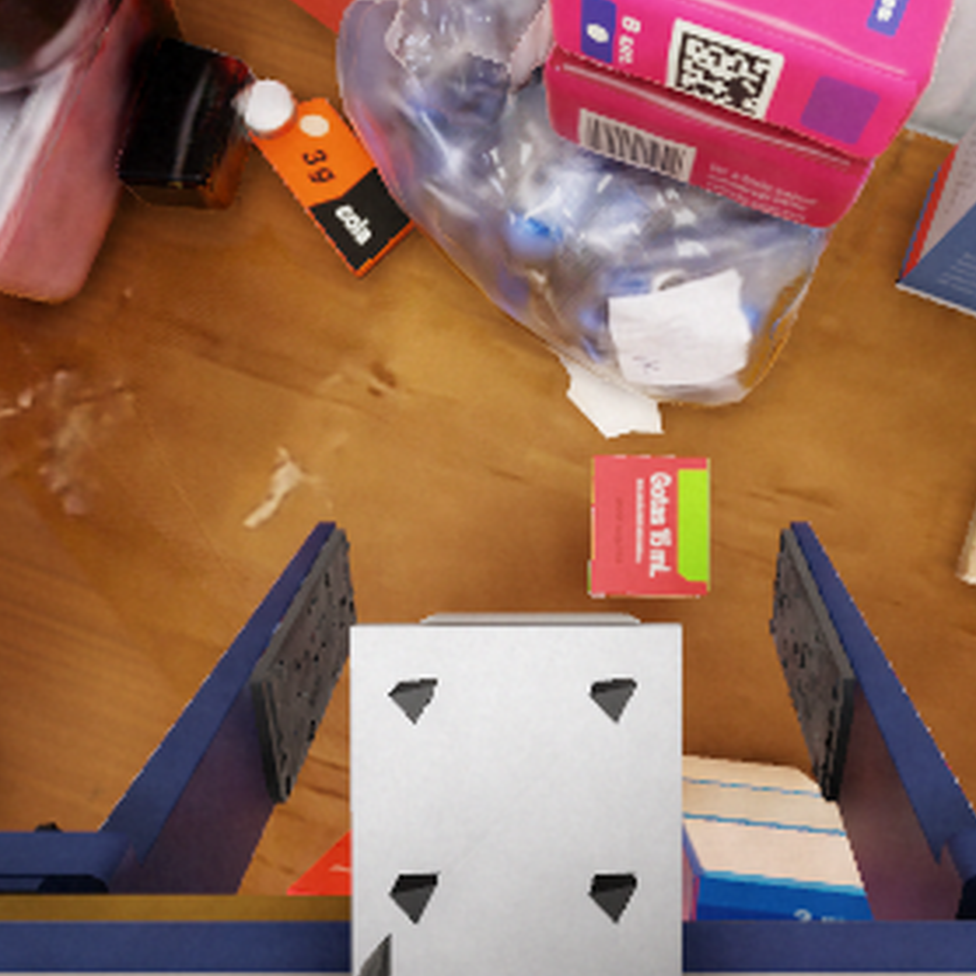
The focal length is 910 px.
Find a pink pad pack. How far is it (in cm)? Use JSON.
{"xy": [641, 131], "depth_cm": 24.8}
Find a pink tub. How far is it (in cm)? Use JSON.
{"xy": [40, 267], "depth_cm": 31.6}
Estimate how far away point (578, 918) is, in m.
0.07
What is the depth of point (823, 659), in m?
0.15
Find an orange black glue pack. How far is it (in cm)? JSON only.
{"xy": [355, 208], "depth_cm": 35.1}
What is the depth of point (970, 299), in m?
0.34
